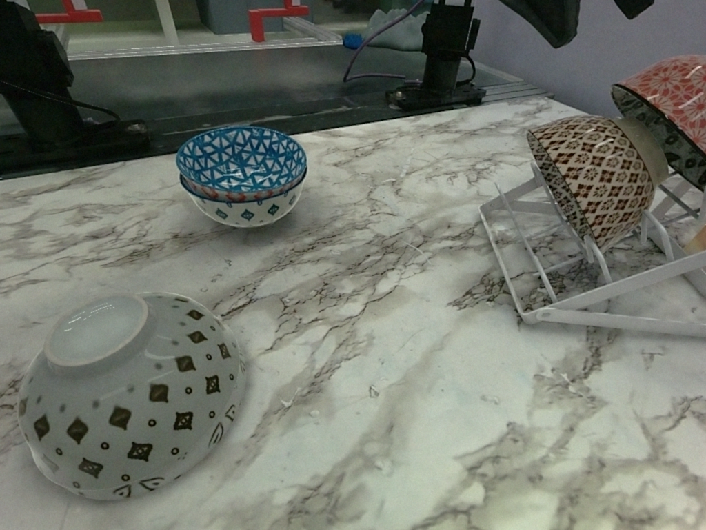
Relative to the camera, the white diamond patterned bowl at (x=131, y=358) sits at a depth of 17.3 cm.
The distance separating the blue triangle patterned bowl at (x=238, y=154) and the white diamond patterned bowl at (x=131, y=358) is roughly 25.7 cm.
The Euclidean distance from the brown patterned bowl at (x=608, y=199) to the white wire dish rack at (x=628, y=284) measures 6.4 cm.
The picture puts the spot at (x=464, y=221) at a depth of 38.3 cm.
Of the spot at (x=67, y=424) and the white wire dish rack at (x=628, y=284), the one with the larger depth is the white wire dish rack at (x=628, y=284).
